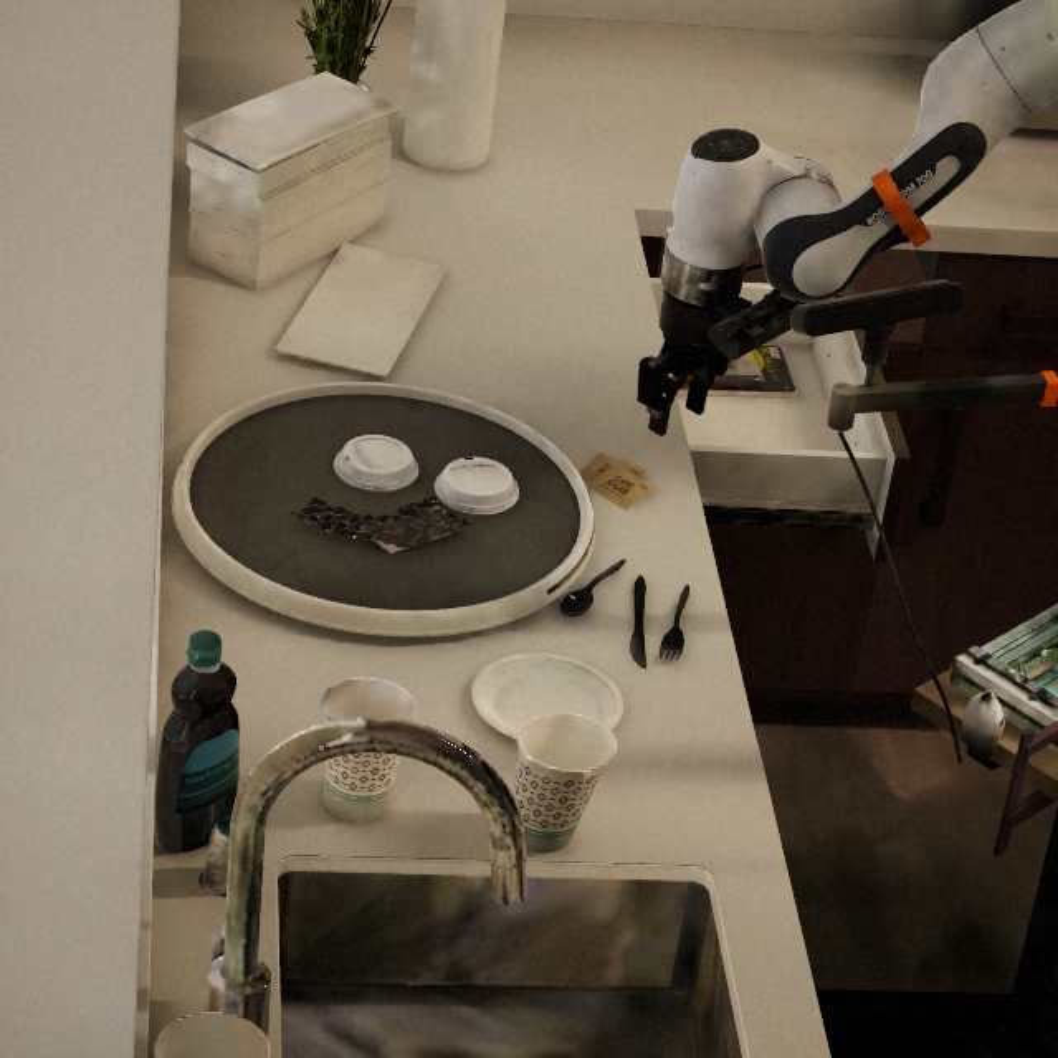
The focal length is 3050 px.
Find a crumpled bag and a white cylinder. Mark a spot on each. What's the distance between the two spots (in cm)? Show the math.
Crumpled bag: pixel (395, 528), depth ≈ 322.6 cm
White cylinder: pixel (447, 109), depth ≈ 392.2 cm
Difference across the image ≈ 53.8 cm
Depth difference = 392.2 - 322.6 = 69.6 cm
Straight-line distance = √(difference across the image² + depth difference²) = √(53.8² + 69.6²) = 88.0 cm
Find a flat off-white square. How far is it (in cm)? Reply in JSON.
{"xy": [352, 331], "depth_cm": 359.3}
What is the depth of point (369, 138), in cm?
373.9
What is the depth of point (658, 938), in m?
2.934
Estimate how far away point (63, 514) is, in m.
1.711
